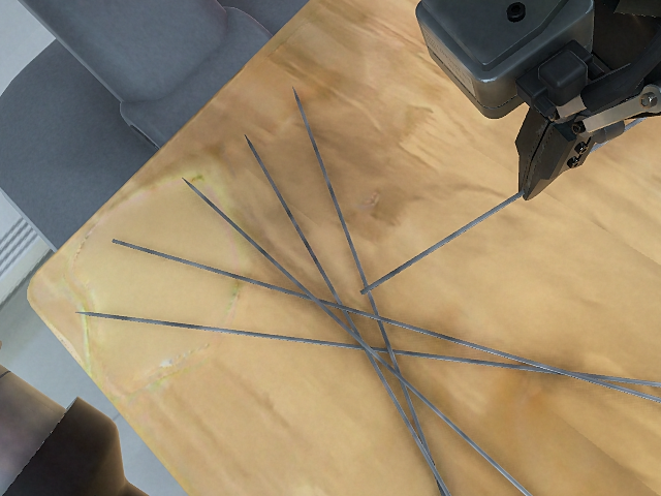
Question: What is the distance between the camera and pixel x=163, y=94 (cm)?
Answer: 74.8 centimetres

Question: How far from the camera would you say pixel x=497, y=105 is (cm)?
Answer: 20.2 centimetres

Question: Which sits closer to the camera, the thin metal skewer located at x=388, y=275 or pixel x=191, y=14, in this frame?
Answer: the thin metal skewer located at x=388, y=275

